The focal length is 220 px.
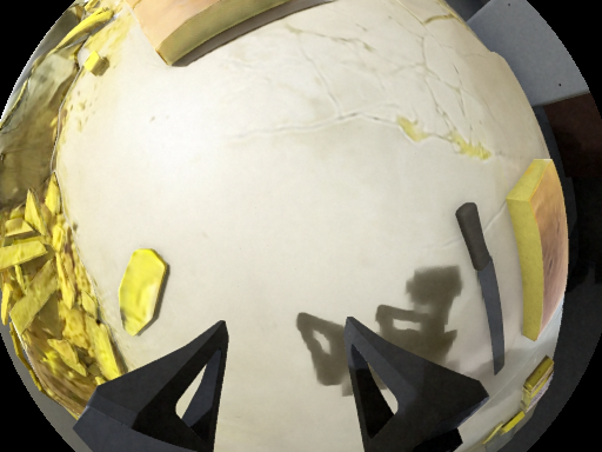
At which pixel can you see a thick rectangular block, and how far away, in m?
[544, 234], 0.136 m

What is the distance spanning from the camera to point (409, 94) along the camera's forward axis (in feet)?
0.509

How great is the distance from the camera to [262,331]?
173 mm

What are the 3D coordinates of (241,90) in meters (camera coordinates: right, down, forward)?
(-0.048, -0.109, 0.149)

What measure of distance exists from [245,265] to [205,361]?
3.86 inches

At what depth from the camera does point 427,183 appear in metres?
0.165

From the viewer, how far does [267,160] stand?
6.19 inches

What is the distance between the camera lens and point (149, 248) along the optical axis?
0.157 m

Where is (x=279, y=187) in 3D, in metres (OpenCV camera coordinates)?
(-0.016, -0.028, 0.160)

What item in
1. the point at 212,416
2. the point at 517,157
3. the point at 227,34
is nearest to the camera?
the point at 212,416

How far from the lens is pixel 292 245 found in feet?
0.543

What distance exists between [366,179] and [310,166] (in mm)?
44

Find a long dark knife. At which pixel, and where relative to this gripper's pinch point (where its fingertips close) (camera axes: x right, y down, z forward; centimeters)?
[481,261], offset (18.3, -1.9, 5.6)

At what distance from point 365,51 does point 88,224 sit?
31.9 cm

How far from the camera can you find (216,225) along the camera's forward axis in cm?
16.1

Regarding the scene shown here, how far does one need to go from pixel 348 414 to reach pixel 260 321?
0.176m

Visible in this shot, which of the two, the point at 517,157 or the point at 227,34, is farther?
the point at 517,157

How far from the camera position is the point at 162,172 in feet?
0.503

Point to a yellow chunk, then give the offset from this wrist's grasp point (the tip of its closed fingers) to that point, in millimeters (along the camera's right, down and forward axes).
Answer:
(140, 296), offset (-139, 11, 52)

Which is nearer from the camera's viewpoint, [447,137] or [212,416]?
[212,416]
